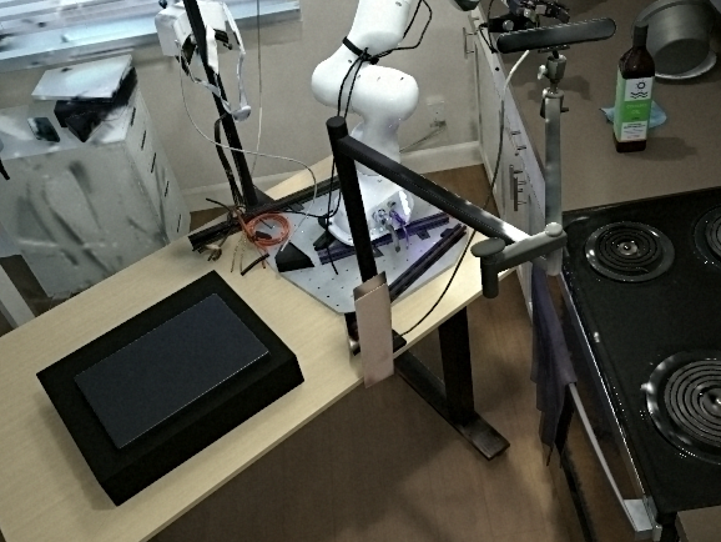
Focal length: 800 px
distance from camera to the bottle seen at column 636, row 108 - 1.85 meters.
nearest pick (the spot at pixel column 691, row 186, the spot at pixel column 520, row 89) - The spot at pixel column 691, row 186.
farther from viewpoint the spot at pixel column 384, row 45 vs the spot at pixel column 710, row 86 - The spot at pixel column 710, row 86.
